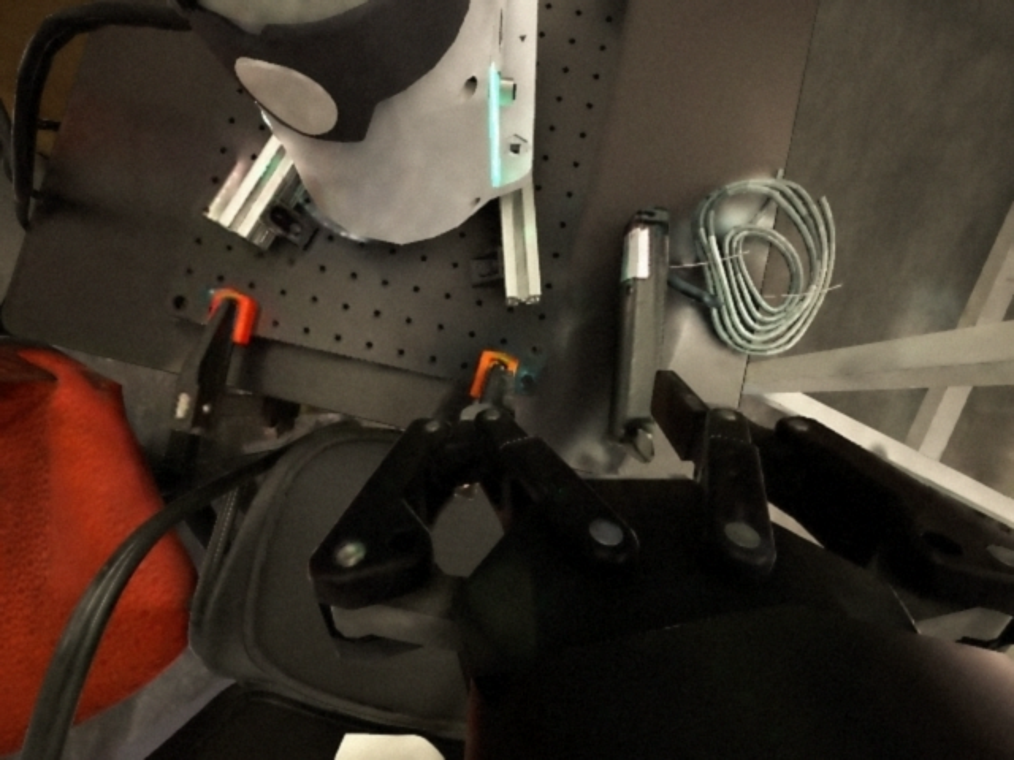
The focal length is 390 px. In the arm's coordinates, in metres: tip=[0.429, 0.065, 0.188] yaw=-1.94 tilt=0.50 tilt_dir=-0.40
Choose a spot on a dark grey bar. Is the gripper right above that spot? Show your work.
Dark grey bar: at (644, 255)
Going straight down, the gripper lands at: (548, 392)
Offset right in the image ≈ 0.066 m
Offset up in the image ≈ 0.097 m
Image right, in the arm's axes = (cos(yaw), sin(yaw)) = (cos(-1.94), sin(-1.94)) = (-0.361, -0.933)
Image up, in the arm's axes = (-sin(yaw), cos(yaw)) = (0.933, -0.361)
Move = offset right × image right + offset up × image up = 0.066 × (-0.361, -0.933) + 0.097 × (0.933, -0.361) = (0.067, -0.097) m
Goal = tip + move = (0.429, 0.065) + (0.067, -0.097) = (0.496, -0.032) m
Length of the move = √(0.067² + (-0.097)²) = 0.118 m
Lined up (within 0.02 m)? 0.118 ≥ 0.02, so no
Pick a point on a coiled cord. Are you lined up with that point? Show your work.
Coiled cord: at (807, 309)
Going straight down, the gripper lands at: (548, 392)
Offset right in the image ≈ 0.210 m
Offset up in the image ≈ 0.066 m
Image right, in the arm's axes = (cos(yaw), sin(yaw)) = (cos(-1.94), sin(-1.94)) = (-0.361, -0.933)
Image up, in the arm's axes = (-sin(yaw), cos(yaw)) = (0.933, -0.361)
Move = offset right × image right + offset up × image up = 0.210 × (-0.361, -0.933) + 0.066 × (0.933, -0.361) = (-0.014, -0.220) m
Goal = tip + move = (0.429, 0.065) + (-0.014, -0.220) = (0.415, -0.155) m
Length of the move = √((-0.014)² + (-0.220)²) = 0.220 m
Lined up (within 0.02 m)? 0.220 ≥ 0.02, so no
